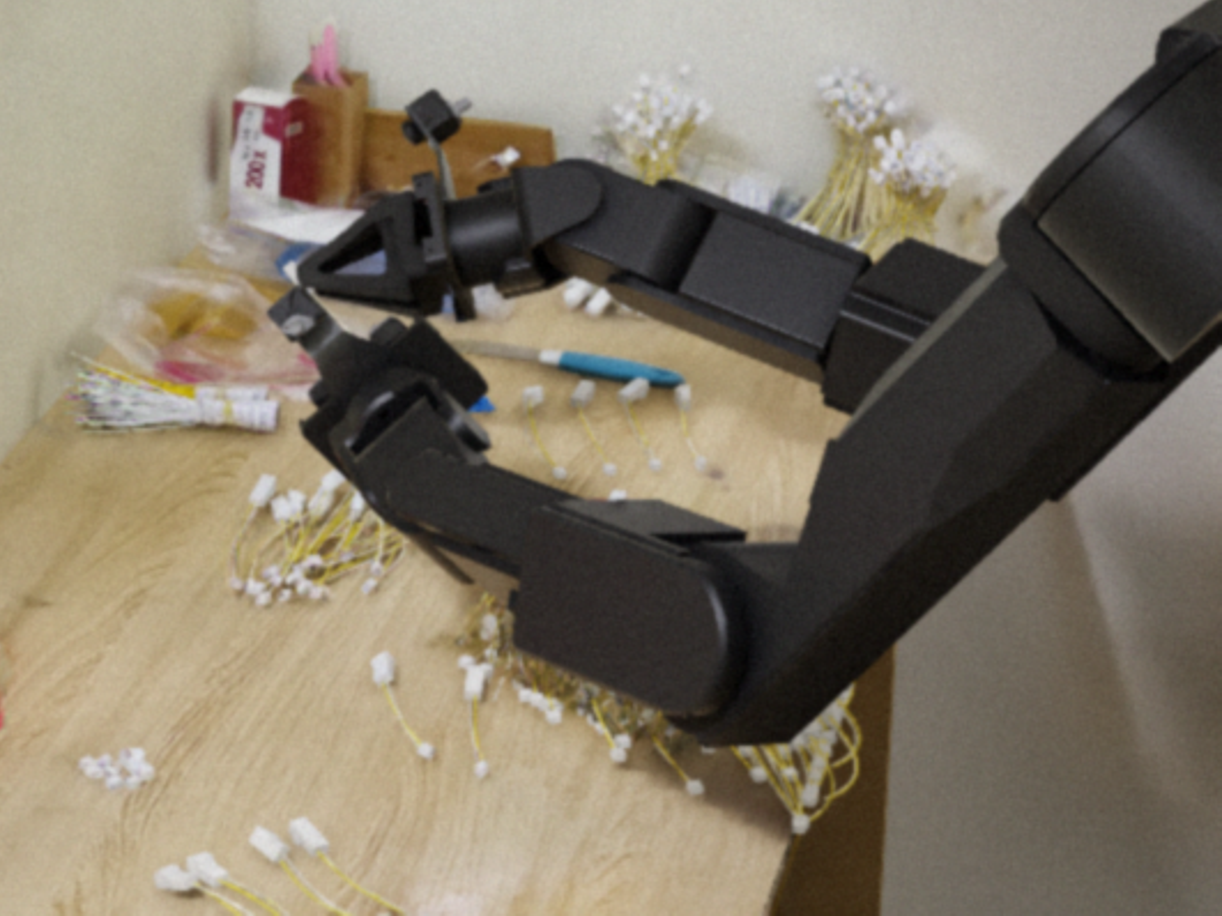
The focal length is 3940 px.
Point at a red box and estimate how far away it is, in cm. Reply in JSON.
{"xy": [258, 113], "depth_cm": 304.4}
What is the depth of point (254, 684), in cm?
235.7
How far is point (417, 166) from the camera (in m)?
3.10
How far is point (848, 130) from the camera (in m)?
3.00
